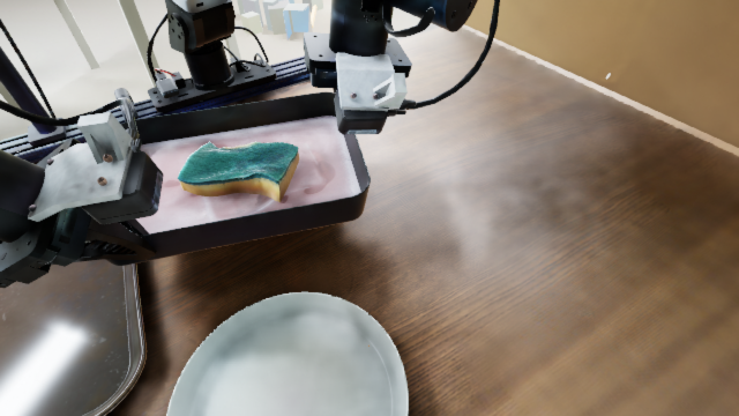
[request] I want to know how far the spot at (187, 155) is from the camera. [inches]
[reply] roughly 18 inches
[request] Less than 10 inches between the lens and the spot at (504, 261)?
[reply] no
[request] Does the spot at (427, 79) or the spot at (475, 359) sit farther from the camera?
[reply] the spot at (427, 79)
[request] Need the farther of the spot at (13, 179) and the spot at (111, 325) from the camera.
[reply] the spot at (111, 325)
